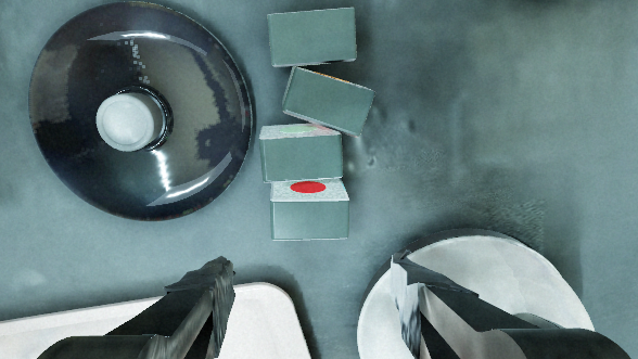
[INFO] more remote of the spot at (369, 175) and the pot lid at (129, 127): spot at (369, 175)
[INFO] the spot at (387, 69) z-depth (cm): 20.5
[INFO] est. distance the dark green block at (281, 148) to the pot lid at (129, 127) (cm): 6.9
[INFO] the spot at (222, 289) vs the dark green block at (281, 148) closest: spot at (222, 289)
[INFO] the spot at (241, 9)/the spot at (255, 270) farther from lens: spot at (255, 270)
[INFO] distance camera to the spot at (253, 208) (cm): 22.2
